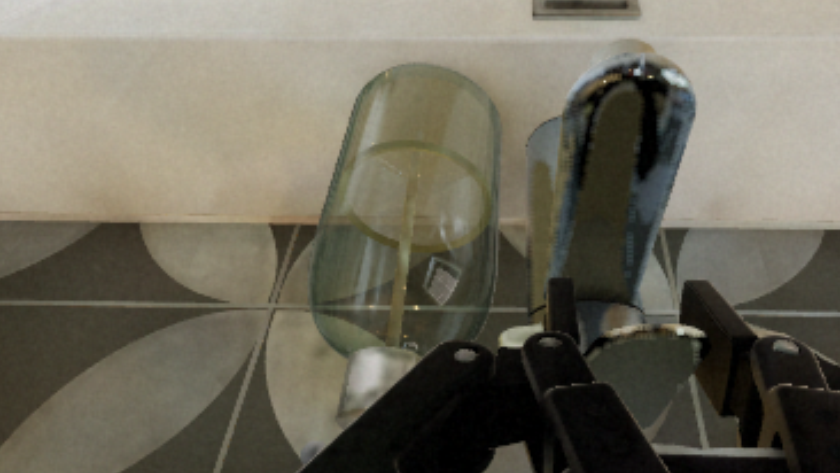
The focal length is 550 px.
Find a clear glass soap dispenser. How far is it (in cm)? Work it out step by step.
Position in the image: (439, 194)
Endpoints: (312, 242), (497, 250)
Size in the image = √((497 - 312)² + (250 - 242)²) = 185 px
Actual size ≈ 7.0 cm
Depth = focal length · actual size / size in the image = 550 · 7.0 / 185 = 20.8 cm
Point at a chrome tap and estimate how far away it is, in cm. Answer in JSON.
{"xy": [630, 134], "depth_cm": 15.3}
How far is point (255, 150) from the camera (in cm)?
30.3
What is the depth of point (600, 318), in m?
0.205
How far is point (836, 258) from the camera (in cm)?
32.3
